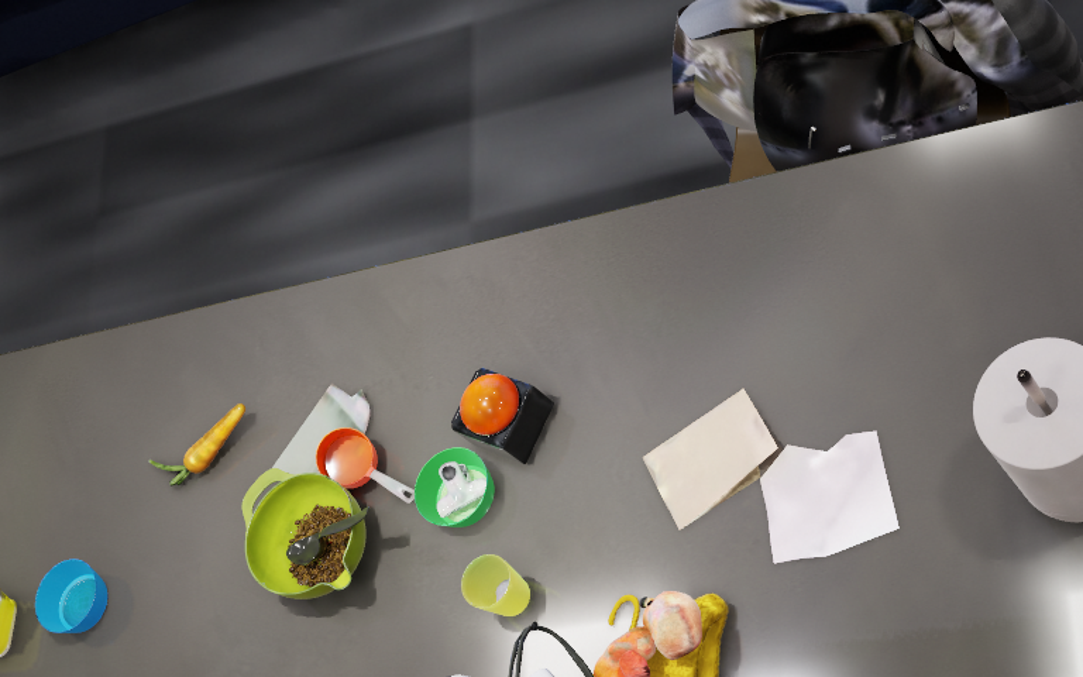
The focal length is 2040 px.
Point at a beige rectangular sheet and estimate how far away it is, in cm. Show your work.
Pixel: (711, 454)
Edges: (661, 493), (764, 424)
Span in the image = √((764 - 661)² + (493 - 424)²) = 124 px
Physical span ≈ 17.5 cm
Depth = focal length · physical span / span in the image = 2040 · 17.5 / 124 = 287.9 cm
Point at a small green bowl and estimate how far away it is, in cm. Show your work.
Pixel: (433, 485)
Edges: (414, 487), (494, 487)
Span in the image = 494 - 414 = 80 px
Physical span ≈ 12.3 cm
Depth = focal length · physical span / span in the image = 2040 · 12.3 / 80 = 313.6 cm
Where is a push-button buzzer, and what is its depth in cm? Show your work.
Pixel: (508, 430)
Edges: (462, 396), (541, 432)
Span in the image = √((541 - 462)² + (432 - 396)²) = 87 px
Physical span ≈ 13.2 cm
Depth = focal length · physical span / span in the image = 2040 · 13.2 / 87 = 309.5 cm
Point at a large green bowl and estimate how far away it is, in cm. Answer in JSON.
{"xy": [274, 521], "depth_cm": 307.5}
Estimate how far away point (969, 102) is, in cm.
288.9
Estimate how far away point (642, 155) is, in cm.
422.1
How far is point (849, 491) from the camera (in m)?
2.724
